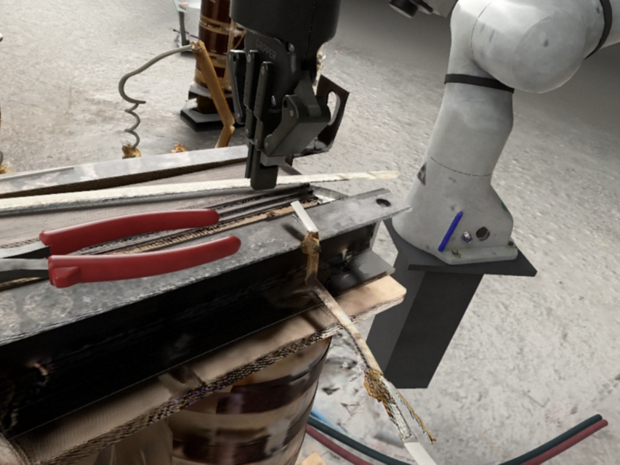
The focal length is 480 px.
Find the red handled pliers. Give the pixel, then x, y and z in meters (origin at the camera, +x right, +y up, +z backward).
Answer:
[11, 268], at (-0.172, -0.021, -0.284)

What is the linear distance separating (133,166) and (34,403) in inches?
8.19

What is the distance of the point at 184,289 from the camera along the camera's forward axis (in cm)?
37.6

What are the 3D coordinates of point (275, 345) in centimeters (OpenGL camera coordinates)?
(-2.8, -9.2, -39.4)

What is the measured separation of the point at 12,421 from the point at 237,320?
0.168m

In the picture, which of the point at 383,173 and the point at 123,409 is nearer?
the point at 123,409

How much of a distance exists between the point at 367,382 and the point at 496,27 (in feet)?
1.624

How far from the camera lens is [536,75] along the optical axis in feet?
1.866

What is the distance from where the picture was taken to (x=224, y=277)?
0.399 metres

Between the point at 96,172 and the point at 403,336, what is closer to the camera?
the point at 96,172

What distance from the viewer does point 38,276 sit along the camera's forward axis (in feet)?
0.953

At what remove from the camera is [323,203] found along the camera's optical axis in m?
0.443

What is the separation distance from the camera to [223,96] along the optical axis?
1.658 ft

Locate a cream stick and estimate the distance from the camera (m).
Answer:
(178, 187), 0.374 m

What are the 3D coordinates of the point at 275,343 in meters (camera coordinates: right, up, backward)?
(-0.028, -0.091, -0.396)

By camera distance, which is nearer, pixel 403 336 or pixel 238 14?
pixel 238 14

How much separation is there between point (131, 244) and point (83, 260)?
55 millimetres

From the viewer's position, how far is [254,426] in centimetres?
46.8

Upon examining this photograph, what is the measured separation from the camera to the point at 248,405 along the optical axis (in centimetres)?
44.3
